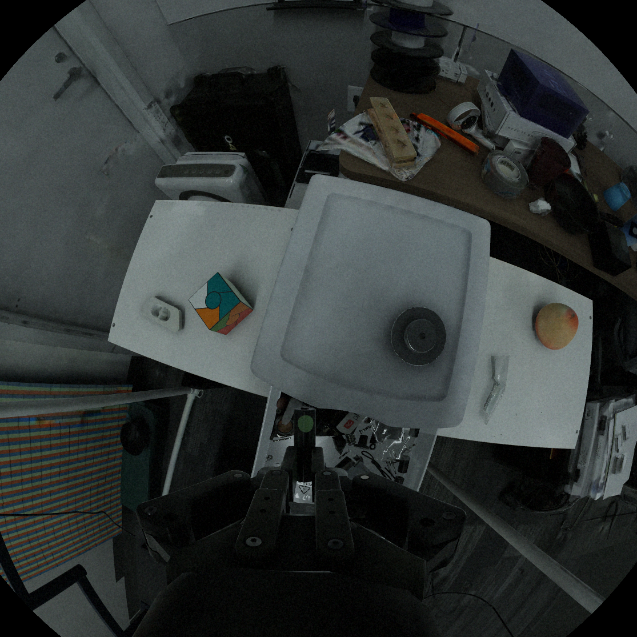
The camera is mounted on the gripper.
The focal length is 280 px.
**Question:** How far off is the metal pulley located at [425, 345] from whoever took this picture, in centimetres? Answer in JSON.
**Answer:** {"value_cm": 18.7}

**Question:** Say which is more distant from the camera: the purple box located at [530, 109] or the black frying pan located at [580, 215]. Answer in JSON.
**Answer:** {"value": "black frying pan"}

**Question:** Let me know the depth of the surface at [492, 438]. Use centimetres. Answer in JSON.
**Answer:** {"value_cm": 34.0}

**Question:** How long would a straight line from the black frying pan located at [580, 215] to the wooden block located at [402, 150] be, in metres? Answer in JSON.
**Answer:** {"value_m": 0.539}

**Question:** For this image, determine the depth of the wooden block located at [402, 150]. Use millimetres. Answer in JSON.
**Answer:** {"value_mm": 471}

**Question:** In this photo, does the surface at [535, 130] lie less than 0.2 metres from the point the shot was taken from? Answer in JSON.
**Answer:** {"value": false}

